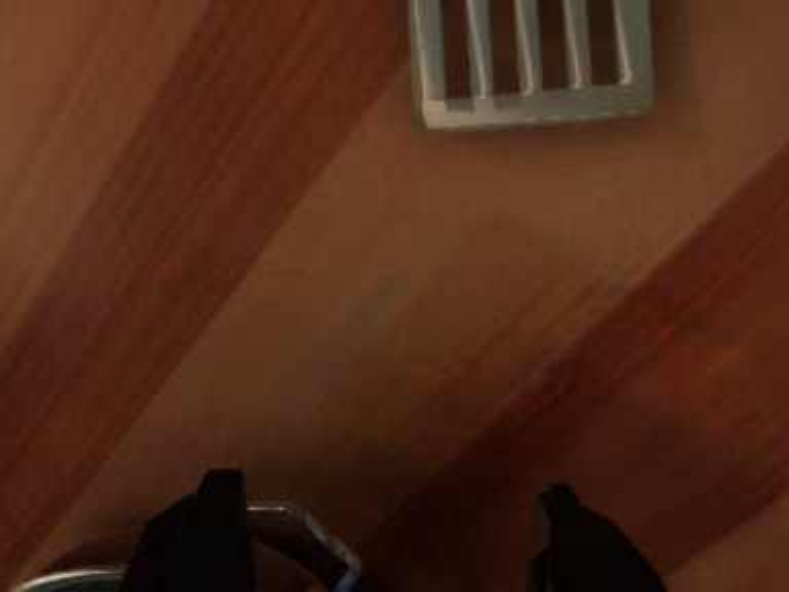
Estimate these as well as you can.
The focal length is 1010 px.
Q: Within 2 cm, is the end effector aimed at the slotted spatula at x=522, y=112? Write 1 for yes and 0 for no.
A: 0
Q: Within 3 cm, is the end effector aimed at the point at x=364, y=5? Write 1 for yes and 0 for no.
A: 0
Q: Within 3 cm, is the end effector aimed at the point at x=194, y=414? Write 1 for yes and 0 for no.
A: 0
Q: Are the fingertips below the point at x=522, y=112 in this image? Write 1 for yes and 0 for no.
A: 1
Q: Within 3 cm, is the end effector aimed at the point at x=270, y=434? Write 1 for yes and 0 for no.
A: 0
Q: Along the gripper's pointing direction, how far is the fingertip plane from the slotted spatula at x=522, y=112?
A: Approximately 4.4 cm
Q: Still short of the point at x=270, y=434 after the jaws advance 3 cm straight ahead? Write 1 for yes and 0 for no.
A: 1
